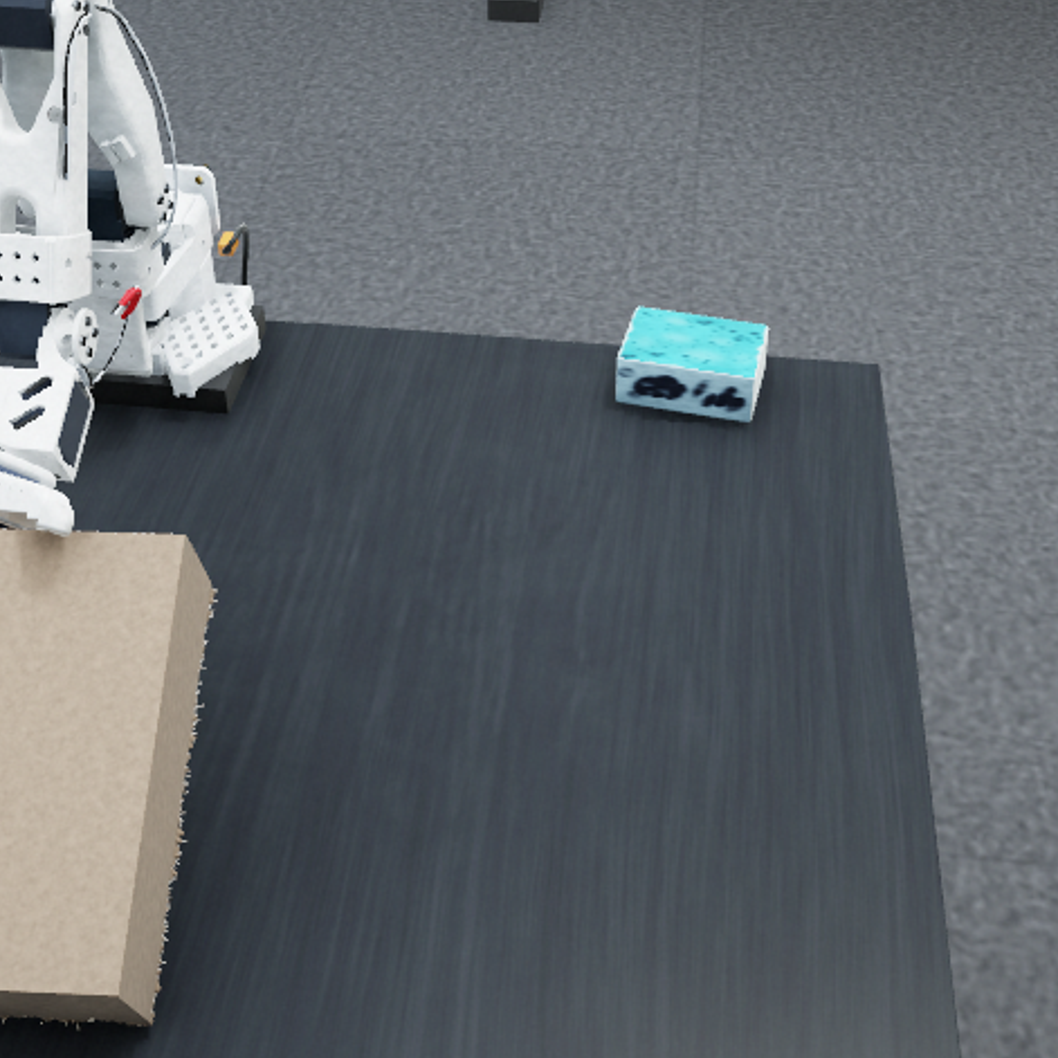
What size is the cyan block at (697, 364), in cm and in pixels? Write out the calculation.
Real size ≈ 7.5 cm
Opposite edges: (618, 353), (763, 374)
Apparent size = √((763 - 618)² + (374 - 353)²) = 147 px
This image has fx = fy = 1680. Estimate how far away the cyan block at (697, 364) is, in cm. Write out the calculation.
Distance = focal length × real size / apparent size = 1680 × 7.5 / 147 = 85.7 cm
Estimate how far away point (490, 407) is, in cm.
88.8
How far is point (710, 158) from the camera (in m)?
1.995
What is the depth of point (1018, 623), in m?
1.384
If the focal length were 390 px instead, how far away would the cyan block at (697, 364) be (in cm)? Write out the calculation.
Distance = focal length × real size / apparent size = 390 × 7.5 / 147 = 19.9 cm
